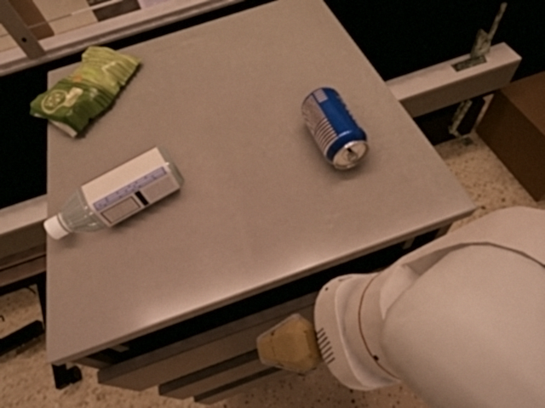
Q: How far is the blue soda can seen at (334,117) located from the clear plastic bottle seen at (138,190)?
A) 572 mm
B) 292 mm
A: B) 292 mm
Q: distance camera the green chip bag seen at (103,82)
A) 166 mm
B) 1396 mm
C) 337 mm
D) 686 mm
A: D) 686 mm
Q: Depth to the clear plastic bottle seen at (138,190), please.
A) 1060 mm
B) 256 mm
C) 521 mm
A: C) 521 mm
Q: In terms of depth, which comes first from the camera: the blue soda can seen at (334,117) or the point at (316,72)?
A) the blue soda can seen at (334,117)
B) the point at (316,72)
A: A) the blue soda can seen at (334,117)
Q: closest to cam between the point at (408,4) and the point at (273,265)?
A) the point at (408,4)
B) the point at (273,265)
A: B) the point at (273,265)
